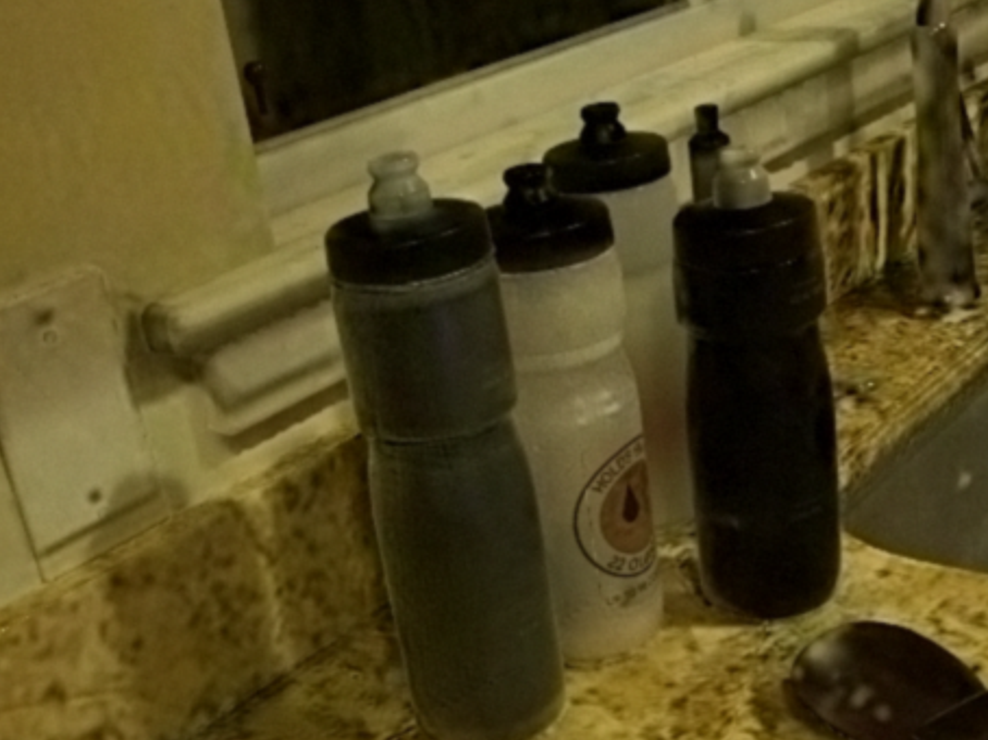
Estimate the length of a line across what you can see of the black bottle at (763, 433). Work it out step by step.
Actual span ≈ 7.1 cm
Edge pixels: (685, 440), (835, 427)
Span in the image = √((835 − 685)² + (440 − 427)²) = 151 px
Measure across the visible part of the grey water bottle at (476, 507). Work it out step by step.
Actual span ≈ 7.1 cm
Edge pixels: (374, 524), (537, 497)
Span in the image = √((537 − 374)² + (524 − 497)²) = 165 px
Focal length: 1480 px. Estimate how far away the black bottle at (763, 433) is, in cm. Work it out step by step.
Depth = focal length × actual span ÷ span in the image = 1480 × 7.1 ÷ 151 = 69.6 cm
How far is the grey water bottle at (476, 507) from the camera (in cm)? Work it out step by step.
Depth = focal length × actual span ÷ span in the image = 1480 × 7.1 ÷ 165 = 63.7 cm
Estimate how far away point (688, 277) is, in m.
0.672
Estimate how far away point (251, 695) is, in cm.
74.5
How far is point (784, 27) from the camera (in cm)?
114.2
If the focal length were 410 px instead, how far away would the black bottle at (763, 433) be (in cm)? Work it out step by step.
Depth = focal length × actual span ÷ span in the image = 410 × 7.1 ÷ 151 = 19.3 cm
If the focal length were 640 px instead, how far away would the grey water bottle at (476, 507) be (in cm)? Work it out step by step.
Depth = focal length × actual span ÷ span in the image = 640 × 7.1 ÷ 165 = 27.5 cm
